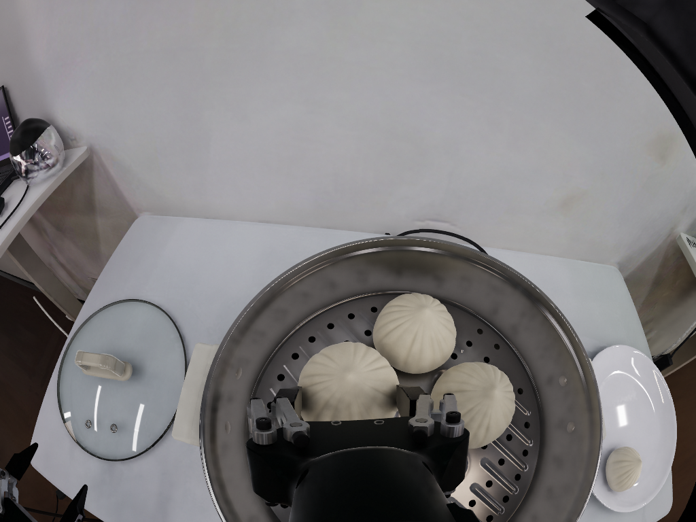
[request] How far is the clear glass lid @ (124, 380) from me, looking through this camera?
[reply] 333 millimeters
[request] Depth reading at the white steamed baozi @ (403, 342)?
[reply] 238 millimeters
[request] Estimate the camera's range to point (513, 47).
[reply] 286 millimeters
